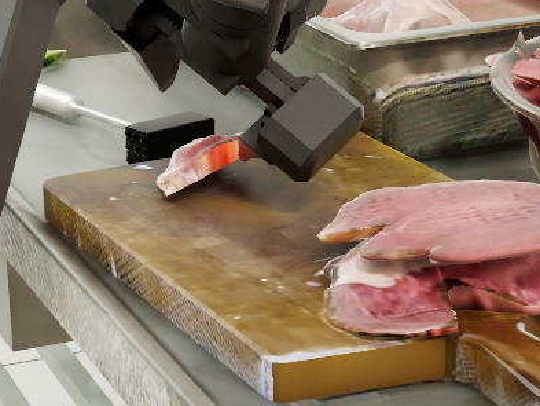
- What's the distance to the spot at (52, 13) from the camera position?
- about 0.74 m
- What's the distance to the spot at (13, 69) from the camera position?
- about 0.70 m
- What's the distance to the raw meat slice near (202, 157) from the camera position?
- about 1.18 m
